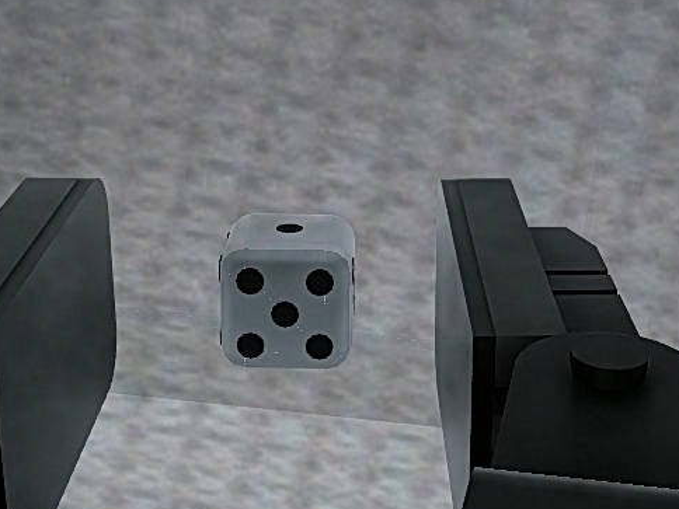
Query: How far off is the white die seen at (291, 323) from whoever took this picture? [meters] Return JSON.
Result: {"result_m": 0.147}
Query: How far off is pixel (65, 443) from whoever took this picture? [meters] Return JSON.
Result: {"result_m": 0.113}
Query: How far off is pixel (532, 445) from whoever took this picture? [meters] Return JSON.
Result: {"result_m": 0.075}
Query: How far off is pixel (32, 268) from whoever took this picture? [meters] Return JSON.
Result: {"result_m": 0.102}
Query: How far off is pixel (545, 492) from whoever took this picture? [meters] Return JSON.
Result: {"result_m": 0.061}
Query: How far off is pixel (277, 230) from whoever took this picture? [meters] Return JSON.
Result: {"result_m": 0.150}
